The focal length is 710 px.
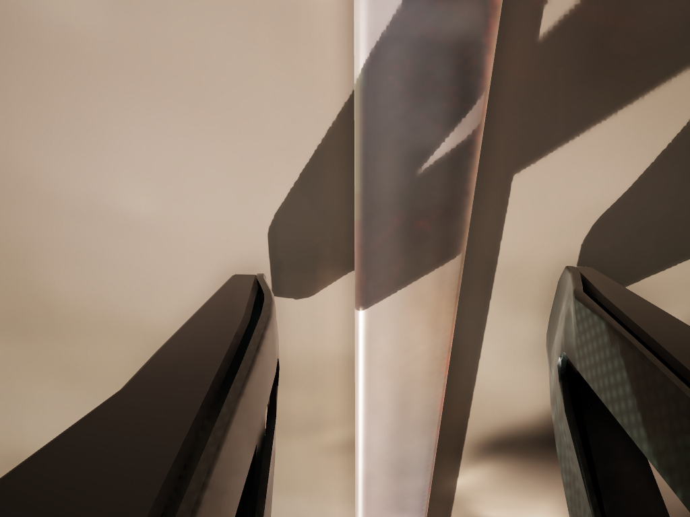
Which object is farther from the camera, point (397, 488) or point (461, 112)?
point (397, 488)

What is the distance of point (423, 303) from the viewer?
0.094 m

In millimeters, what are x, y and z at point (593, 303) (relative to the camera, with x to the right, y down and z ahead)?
(27, 5, 78)

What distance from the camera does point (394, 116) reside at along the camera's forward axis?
3.03 inches

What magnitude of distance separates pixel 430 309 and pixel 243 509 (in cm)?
3.4

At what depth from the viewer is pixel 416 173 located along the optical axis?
0.081 metres

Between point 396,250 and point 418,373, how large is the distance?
2.3cm

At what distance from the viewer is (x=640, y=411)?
66mm

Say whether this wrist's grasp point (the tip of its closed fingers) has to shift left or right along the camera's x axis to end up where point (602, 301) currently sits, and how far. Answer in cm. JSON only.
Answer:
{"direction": "right", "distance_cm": 1.9}

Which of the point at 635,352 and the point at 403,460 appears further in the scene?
the point at 403,460

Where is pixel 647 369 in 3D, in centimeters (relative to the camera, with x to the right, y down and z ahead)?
(2.7, 1.0, 6.4)

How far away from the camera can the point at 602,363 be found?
0.074 m

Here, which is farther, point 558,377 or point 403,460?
point 403,460

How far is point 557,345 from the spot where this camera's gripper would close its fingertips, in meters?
0.019

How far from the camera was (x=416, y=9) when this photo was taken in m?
0.070

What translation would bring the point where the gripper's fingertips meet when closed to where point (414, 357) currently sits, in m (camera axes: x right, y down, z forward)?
(0.000, 0.005, 0.003)

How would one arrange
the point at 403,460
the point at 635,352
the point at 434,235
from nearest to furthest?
the point at 635,352 < the point at 434,235 < the point at 403,460

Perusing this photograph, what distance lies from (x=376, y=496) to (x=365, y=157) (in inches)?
2.58

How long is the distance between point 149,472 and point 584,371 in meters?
0.051

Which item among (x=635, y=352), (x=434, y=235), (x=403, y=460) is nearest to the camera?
(x=635, y=352)

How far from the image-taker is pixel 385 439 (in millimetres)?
111

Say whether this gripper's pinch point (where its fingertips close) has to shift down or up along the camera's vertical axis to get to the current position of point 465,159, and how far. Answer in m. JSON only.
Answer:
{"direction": "up", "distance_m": 0.020}

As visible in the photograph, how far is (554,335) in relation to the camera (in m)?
0.097

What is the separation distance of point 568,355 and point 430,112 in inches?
1.32

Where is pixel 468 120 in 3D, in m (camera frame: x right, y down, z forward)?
(0.014, -0.015, 0.077)

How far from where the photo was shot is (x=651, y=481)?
0.082 m
